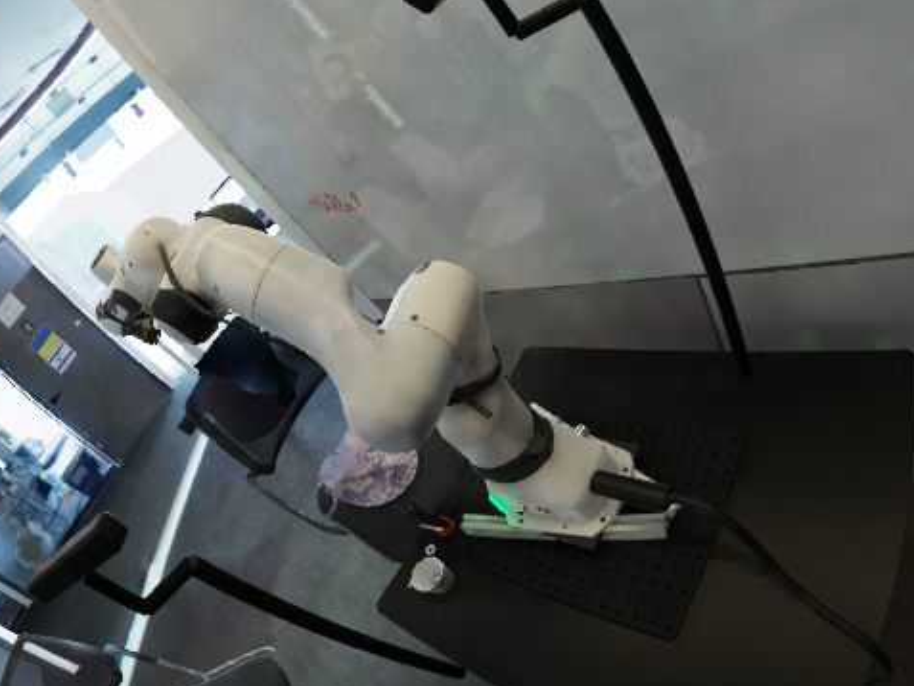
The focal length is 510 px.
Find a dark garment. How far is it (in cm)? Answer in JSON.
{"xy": [242, 361], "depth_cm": 126.4}
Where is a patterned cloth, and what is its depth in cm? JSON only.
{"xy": [382, 481], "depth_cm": 113.6}
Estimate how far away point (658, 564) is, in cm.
53.8
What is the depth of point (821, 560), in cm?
39.6
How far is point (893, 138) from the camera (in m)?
0.422
